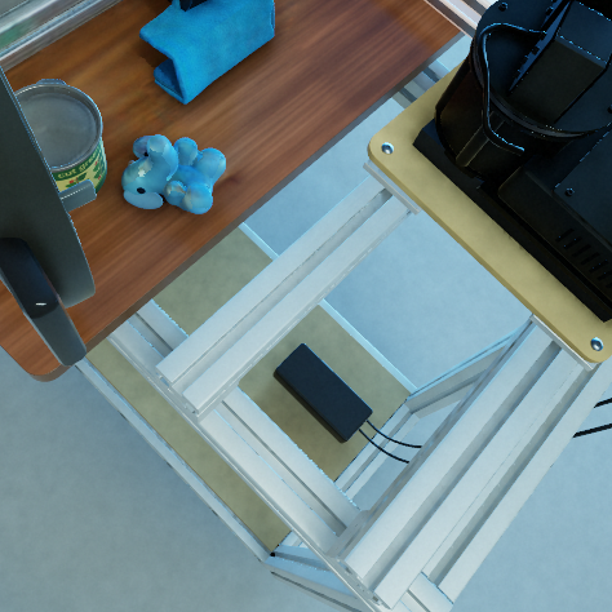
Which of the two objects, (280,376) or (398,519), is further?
(280,376)

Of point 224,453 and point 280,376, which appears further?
point 280,376

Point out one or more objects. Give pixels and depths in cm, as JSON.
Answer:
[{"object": "blue folded cloth", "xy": [238, 27], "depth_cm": 47.7}, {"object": "blue toy", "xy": [190, 168], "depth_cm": 43.5}]

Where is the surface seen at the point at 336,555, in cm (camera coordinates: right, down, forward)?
(1.8, 14.9, 38.7)

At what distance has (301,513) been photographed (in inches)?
16.65

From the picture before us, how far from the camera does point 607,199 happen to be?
0.390 m

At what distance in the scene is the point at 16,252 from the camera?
0.171m

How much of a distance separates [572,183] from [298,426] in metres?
0.717

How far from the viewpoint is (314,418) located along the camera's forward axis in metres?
1.040

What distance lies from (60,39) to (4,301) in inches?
8.54

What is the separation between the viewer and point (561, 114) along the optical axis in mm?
349

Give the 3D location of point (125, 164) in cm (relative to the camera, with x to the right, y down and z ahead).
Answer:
(-13.2, -10.3, 46.1)

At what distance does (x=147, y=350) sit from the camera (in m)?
0.439

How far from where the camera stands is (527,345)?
42.9cm

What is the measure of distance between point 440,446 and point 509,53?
0.237m

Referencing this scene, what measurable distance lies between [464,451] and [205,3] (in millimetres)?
366

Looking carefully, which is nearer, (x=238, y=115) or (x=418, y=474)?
(x=418, y=474)

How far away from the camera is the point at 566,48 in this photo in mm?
314
